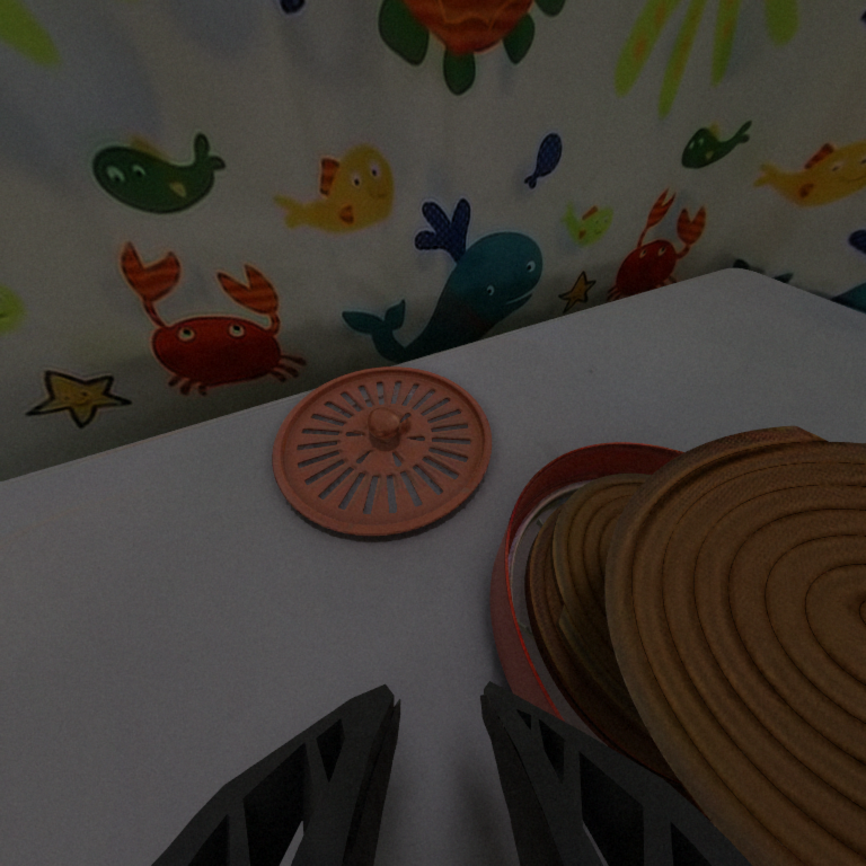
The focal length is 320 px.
Compared with the jaws, is the pink slotted lid located at (372, 430) on the left or the right? Left
What lateral offset do the fingertips have to make up to be aligned with the brown mosquito coil located at (548, 609)? In mm, please. 49mm to the right
What's the distance between the gripper's fingertips and point (452, 401)? In mm, please. Around 218mm
how much sideways and how much vertical for the gripper to target point (537, 555)
In mm, please. 49mm to the right / 14mm up
What move do the gripper fingers need, in their own frame, to reach point (769, 573)? In mm, please. 90mm to the right / 29mm up / 7mm forward
